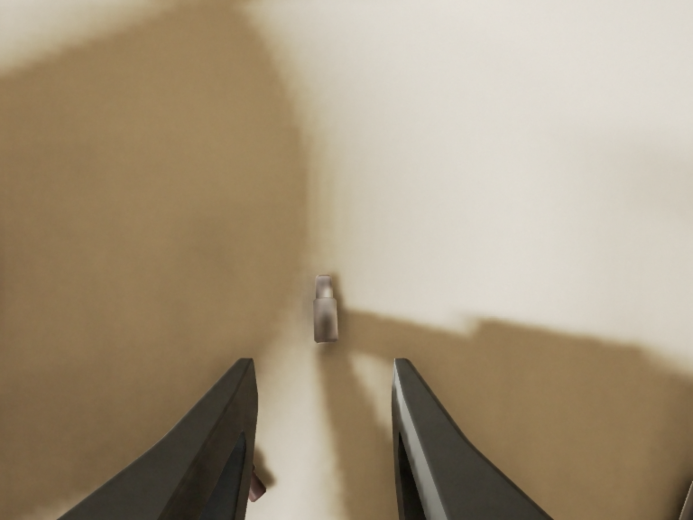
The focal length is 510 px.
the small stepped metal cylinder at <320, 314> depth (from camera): 144mm.
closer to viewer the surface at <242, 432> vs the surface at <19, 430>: The surface at <242, 432>.
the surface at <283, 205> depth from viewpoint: 160mm.
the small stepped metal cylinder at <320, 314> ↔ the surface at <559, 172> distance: 88mm.
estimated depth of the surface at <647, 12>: 176mm.
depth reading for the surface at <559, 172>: 162mm.
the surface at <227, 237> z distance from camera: 157mm.
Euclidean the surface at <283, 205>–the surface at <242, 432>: 78mm.
